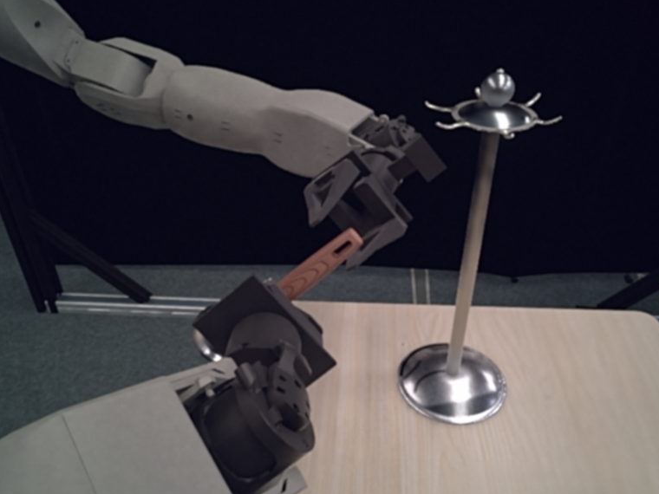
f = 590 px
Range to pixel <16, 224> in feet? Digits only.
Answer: 5.7
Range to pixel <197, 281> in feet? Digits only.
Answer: 6.7
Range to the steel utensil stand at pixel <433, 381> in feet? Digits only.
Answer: 2.6
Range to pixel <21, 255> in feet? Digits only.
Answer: 5.9
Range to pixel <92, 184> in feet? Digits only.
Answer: 6.2
